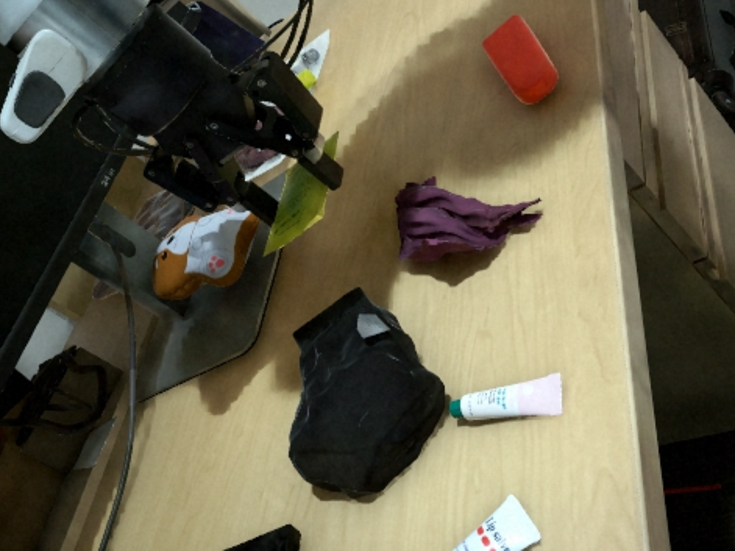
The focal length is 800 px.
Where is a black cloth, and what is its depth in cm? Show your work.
Position in the image: (376, 403)
Edge pixels: (288, 447), (416, 353)
Size in the image = √((416 − 288)² + (447 − 353)²) = 159 px
Physical size ≈ 10.4 cm
Depth = focal length × physical size / size in the image = 800 × 10.4 / 159 = 52.3 cm
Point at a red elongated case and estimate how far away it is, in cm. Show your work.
Position in the image: (531, 71)
Edge pixels: (501, 75), (542, 47)
Size in the image = √((542 − 501)² + (75 − 47)²) = 50 px
Physical size ≈ 4.0 cm
Depth = focal length × physical size / size in the image = 800 × 4.0 / 50 = 64.0 cm
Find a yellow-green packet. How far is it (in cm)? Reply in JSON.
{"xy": [301, 214], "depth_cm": 55.8}
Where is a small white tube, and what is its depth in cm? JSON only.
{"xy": [539, 400], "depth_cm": 44.5}
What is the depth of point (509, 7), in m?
0.76
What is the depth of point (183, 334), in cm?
82.6
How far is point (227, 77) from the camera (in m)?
0.53
